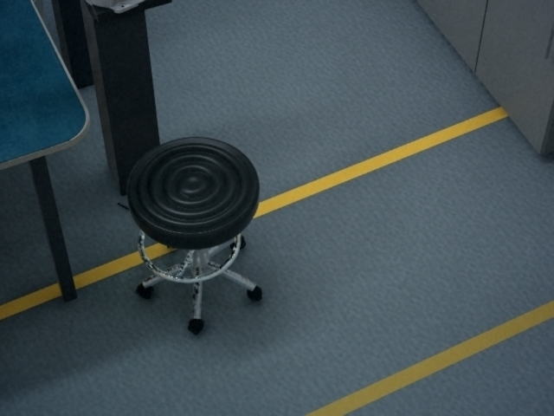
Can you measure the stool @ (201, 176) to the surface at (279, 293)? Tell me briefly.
The stool @ (201, 176) and the surface at (279, 293) are 0.49 meters apart.
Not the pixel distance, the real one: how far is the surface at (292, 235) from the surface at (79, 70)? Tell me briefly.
The real-world distance between the surface at (292, 235) and the surface at (79, 70) is approximately 0.94 meters.
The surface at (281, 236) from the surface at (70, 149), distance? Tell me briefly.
Between the surface at (281, 236) and the surface at (70, 149), the distance is 0.76 meters.
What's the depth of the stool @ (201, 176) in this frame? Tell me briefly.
The depth of the stool @ (201, 176) is 3.10 meters.
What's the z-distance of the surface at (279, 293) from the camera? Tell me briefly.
The camera is separated from the surface at (279, 293) by 3.40 meters.
